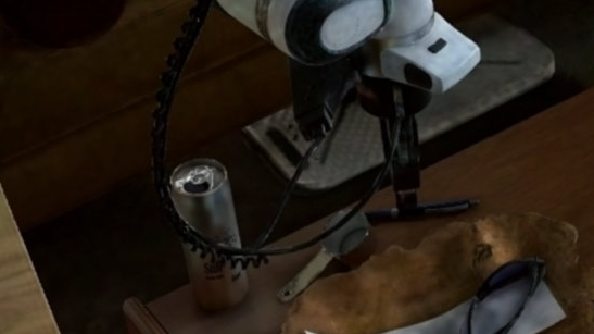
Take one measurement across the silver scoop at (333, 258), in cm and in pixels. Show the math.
Real size ≈ 11.7 cm
Endpoints: (281, 299), (373, 228)
Size in pixels = √((373 - 281)² + (299 - 228)²) = 116 px
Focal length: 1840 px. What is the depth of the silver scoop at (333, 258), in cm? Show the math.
Distance = focal length · real size / size in pixels = 1840 · 11.7 / 116 = 185.6 cm
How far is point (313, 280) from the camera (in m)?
1.868
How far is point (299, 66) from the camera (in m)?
1.786
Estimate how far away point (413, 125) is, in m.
1.820
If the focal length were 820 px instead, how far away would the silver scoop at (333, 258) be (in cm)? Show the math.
Distance = focal length · real size / size in pixels = 820 · 11.7 / 116 = 82.7 cm
